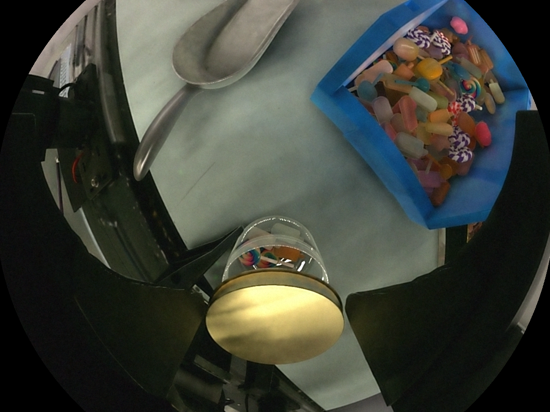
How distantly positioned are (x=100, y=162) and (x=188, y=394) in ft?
0.824

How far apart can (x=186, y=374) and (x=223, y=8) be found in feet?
1.060

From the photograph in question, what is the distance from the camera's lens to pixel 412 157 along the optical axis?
126 mm

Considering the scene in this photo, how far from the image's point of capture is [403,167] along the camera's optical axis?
0.120 metres

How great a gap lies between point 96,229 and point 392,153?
0.352 metres

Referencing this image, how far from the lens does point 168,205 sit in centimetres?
18.6

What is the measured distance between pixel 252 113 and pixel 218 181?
7.3 cm

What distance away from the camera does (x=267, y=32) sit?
0.131m

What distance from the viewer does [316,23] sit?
0.458 feet

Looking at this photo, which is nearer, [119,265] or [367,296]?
[367,296]

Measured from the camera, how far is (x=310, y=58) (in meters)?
0.151

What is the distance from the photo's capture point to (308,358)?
0.104 metres

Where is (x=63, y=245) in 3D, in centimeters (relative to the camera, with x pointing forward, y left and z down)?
(2.3, 4.5, 0.9)

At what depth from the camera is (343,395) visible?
290 mm

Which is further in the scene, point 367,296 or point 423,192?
point 423,192

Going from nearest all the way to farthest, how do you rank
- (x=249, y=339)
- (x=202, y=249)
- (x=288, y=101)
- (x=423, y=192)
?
1. (x=249, y=339)
2. (x=423, y=192)
3. (x=288, y=101)
4. (x=202, y=249)

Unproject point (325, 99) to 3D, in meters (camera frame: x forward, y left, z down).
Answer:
(0.118, -0.035, -0.075)
